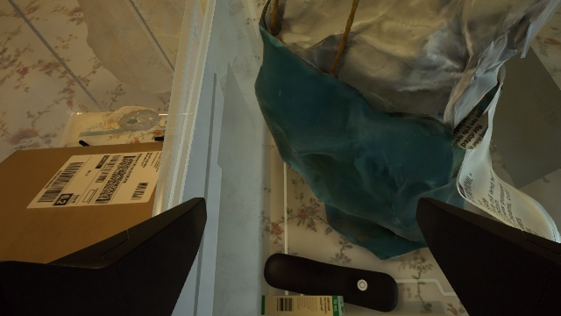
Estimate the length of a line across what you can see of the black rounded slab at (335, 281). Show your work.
True size ≈ 19.1 cm
Edge pixels: (264, 266), (397, 295)
Size in pixels = √((397 - 264)² + (295 - 266)²) = 136 px
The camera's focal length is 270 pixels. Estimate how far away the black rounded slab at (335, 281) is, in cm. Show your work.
Distance = focal length × true size / size in pixels = 270 × 19.1 / 136 = 37.9 cm
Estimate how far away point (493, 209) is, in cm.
23.5
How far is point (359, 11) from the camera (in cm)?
20.4
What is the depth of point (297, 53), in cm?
20.8
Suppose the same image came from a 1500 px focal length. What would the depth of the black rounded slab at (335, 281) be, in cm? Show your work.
Distance = focal length × true size / size in pixels = 1500 × 19.1 / 136 = 210.7 cm
